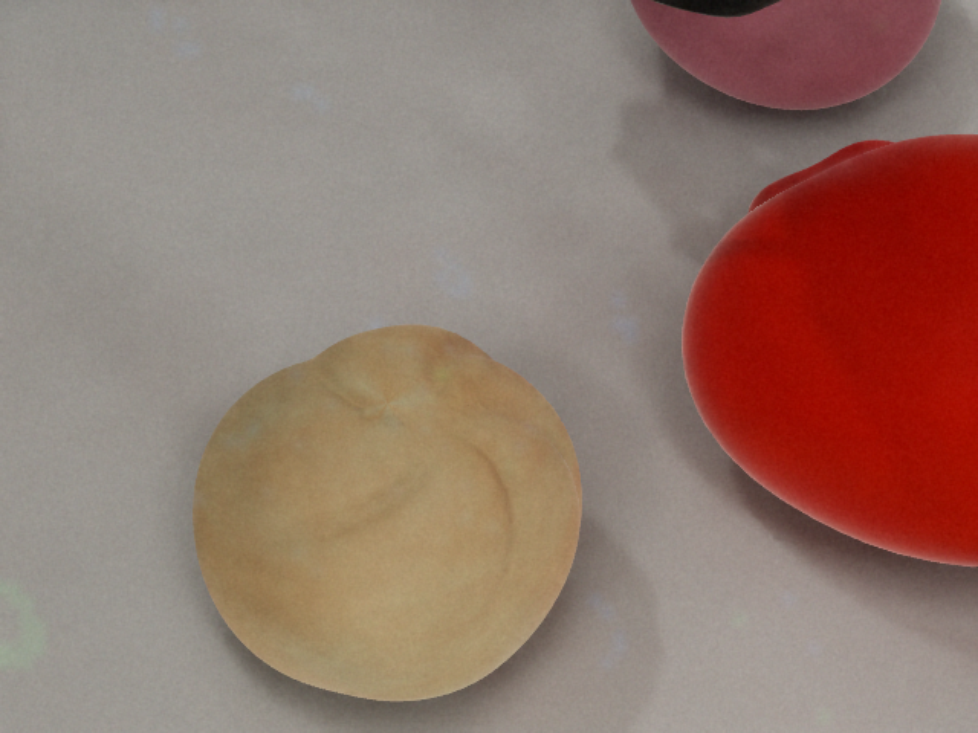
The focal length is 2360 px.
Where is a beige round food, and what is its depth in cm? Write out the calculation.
Pixel: (358, 507)
Edge pixels: (215, 605), (568, 433)
Apparent size = sqrt((568 - 215)**2 + (605 - 433)**2) = 393 px
True size ~ 5.8 cm
Depth = focal length * true size / apparent size = 2360 * 5.8 / 393 = 34.8 cm
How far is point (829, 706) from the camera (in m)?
0.362
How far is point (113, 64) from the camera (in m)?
0.480
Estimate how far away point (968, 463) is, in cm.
34.0
